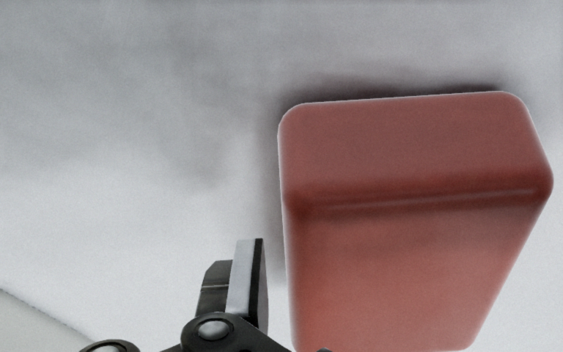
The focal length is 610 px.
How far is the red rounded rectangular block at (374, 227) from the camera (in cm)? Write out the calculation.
Real size ≈ 6.1 cm
Endpoints: (283, 233), (538, 217)
Size in pixels = √((538 − 283)² + (233 − 217)²) = 256 px
Depth = focal length × real size / size in pixels = 610 × 6.1 / 256 = 14.5 cm
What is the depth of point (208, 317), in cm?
11.2
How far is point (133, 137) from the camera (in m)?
0.17
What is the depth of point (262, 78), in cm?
15.4
